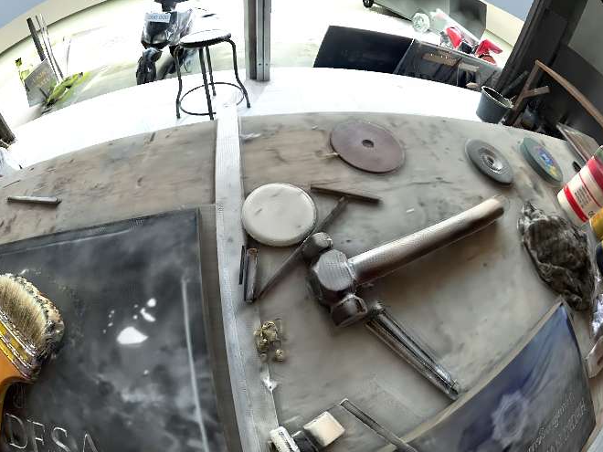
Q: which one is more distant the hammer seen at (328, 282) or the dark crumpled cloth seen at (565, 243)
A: The dark crumpled cloth
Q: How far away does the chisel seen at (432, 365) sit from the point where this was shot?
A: Approximately 188 millimetres
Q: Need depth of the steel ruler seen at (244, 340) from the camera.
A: Approximately 192 millimetres
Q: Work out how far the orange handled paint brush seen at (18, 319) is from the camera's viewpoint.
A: Approximately 130 millimetres
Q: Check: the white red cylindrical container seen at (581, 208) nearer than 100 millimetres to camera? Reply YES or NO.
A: NO
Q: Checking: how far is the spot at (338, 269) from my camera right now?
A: Approximately 209 millimetres
